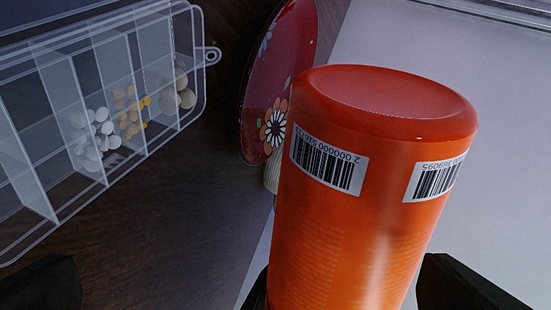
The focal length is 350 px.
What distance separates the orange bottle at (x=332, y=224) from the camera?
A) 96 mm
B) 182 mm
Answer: A
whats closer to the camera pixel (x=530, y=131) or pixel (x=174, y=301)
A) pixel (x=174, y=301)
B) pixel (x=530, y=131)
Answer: A
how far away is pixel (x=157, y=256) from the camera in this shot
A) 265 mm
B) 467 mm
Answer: A
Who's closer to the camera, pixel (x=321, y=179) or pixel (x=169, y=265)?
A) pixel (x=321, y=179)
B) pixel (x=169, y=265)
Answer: A
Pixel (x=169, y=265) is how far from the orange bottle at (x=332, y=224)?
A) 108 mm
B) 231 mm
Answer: B
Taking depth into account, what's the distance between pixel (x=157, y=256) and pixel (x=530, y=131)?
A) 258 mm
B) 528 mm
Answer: B
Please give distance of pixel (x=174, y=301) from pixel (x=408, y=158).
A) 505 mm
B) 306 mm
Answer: B
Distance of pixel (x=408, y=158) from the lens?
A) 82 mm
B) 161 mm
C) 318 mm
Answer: A
